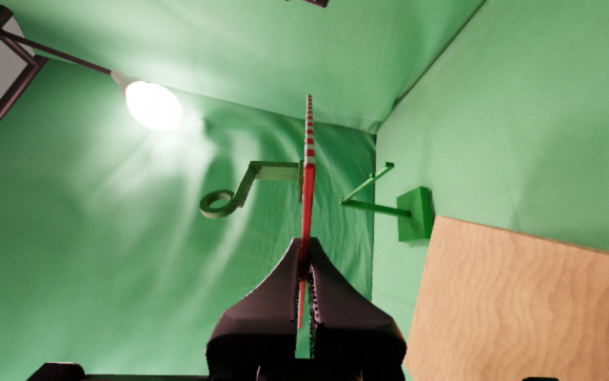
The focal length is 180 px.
For this image, is the green stand near x=412, y=212 less than 8 inches away from the camera? no
Of the point at x=424, y=122 and the point at x=598, y=311, is the latter farther from the camera? no
What's the camera's distance to the point at x=537, y=164 in inches? Number only. 9.0
How far off is the point at x=468, y=121 from whoever took this picture in inches? Number only. 13.0
Where along the depth axis is the point at x=578, y=109, counting from the camera in inches? Number only. 8.0
How far apart, point to point, are the green stand near x=412, y=212 and the point at x=468, y=121 in inches? Number only. 7.7
Work out how far the point at x=395, y=154 is from the camera's viewpoint. Give it in inches. Number only. 21.3
How far does the point at x=46, y=58 lie from the point of view of this shot in inches? Number only. 22.5
